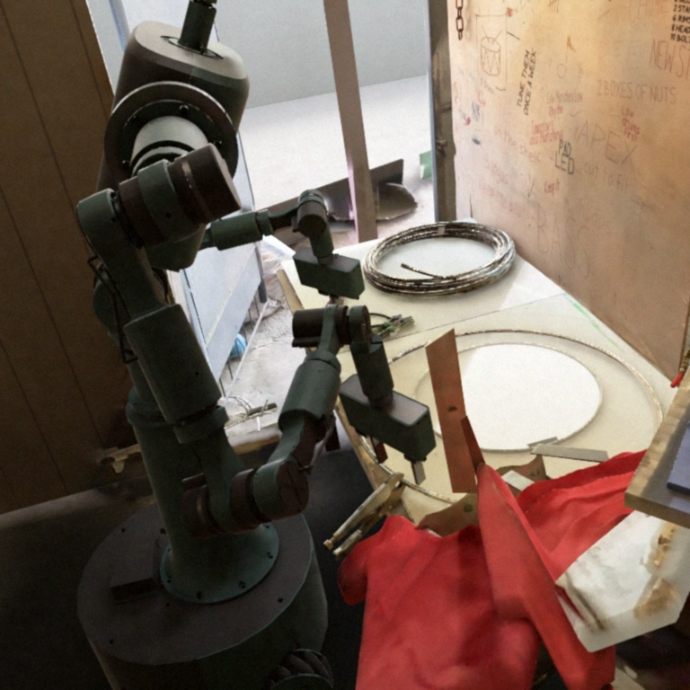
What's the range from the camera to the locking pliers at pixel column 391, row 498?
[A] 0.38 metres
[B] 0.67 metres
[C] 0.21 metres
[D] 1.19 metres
[D]
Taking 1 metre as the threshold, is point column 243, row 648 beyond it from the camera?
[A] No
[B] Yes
[B]
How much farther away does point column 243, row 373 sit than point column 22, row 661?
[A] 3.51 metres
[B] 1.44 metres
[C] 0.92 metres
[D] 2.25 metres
[C]
